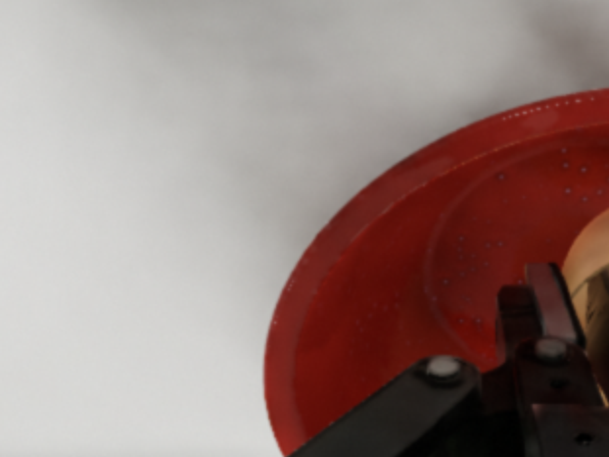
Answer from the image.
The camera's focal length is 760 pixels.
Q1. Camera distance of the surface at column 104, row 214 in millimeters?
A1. 232 millimetres

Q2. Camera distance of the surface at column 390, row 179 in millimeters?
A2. 146 millimetres

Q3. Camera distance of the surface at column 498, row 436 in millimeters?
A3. 117 millimetres

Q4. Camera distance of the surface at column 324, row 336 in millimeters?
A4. 197 millimetres

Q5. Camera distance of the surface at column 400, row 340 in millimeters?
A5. 228 millimetres

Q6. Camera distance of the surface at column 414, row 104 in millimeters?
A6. 198 millimetres

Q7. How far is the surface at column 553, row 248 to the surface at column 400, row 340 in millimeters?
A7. 53 millimetres

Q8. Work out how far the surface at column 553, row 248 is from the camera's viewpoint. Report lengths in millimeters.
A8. 211 millimetres

